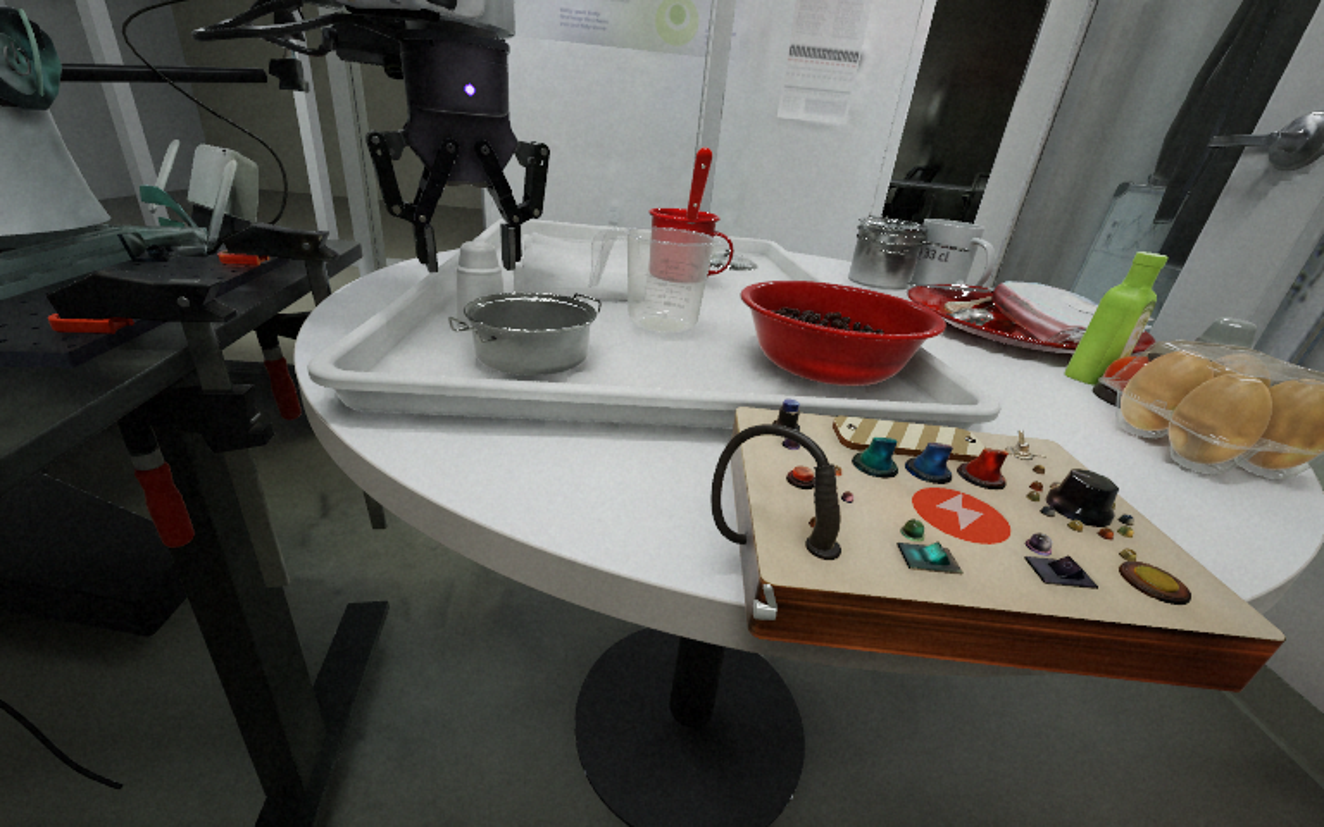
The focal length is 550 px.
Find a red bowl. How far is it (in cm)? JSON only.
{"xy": [819, 352], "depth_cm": 40.6}
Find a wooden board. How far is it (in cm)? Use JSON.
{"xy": [981, 512], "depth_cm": 25.4}
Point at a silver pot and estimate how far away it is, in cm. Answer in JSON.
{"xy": [538, 326], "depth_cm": 47.2}
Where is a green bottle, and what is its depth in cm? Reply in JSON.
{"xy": [1111, 314], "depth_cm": 48.7}
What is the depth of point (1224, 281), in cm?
104.4
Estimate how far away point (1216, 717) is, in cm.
106.1
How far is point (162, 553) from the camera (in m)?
1.071
